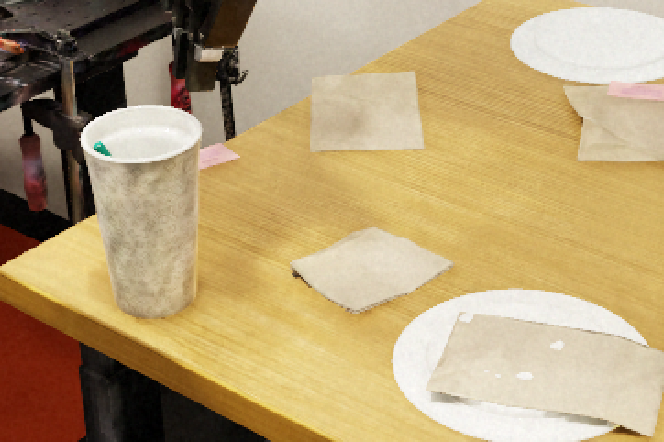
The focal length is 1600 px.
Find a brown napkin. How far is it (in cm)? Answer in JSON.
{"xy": [591, 378], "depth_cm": 112.2}
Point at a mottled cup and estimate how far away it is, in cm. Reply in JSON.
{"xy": [162, 178], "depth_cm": 116.3}
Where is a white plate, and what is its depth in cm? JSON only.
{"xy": [422, 349], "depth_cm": 117.3}
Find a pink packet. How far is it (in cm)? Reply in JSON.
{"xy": [635, 94], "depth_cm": 154.0}
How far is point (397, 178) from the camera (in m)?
1.414
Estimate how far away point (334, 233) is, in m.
1.333
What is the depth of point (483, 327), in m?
1.183
